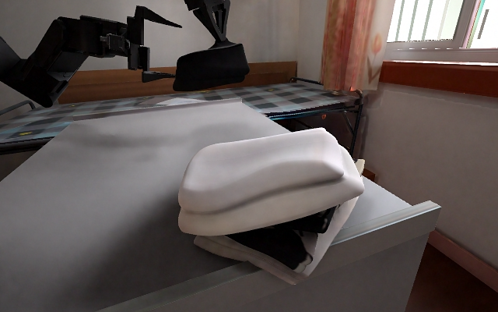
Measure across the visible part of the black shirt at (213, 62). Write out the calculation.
Actual size: about 14.1 cm
Edge pixels: (176, 70), (245, 56)
Size in the image = sqrt((245 - 176)^2 + (70 - 56)^2) = 70 px
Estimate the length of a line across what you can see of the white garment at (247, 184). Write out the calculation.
Actual size: about 16.3 cm
Edge pixels: (178, 195), (356, 168)
Size in the image = sqrt((356 - 178)^2 + (195 - 168)^2) = 180 px
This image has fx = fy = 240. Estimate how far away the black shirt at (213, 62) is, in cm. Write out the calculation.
Depth = focal length * actual size / size in the image = 240 * 14.1 / 70 = 48.3 cm
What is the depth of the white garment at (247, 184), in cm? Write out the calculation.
Depth = focal length * actual size / size in the image = 240 * 16.3 / 180 = 21.7 cm
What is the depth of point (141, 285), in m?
0.23
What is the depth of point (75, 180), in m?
0.43
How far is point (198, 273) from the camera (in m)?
0.24
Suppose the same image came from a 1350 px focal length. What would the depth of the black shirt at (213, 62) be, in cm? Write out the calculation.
Depth = focal length * actual size / size in the image = 1350 * 14.1 / 70 = 271.9 cm
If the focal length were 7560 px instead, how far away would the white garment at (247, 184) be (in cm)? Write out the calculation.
Depth = focal length * actual size / size in the image = 7560 * 16.3 / 180 = 684.6 cm
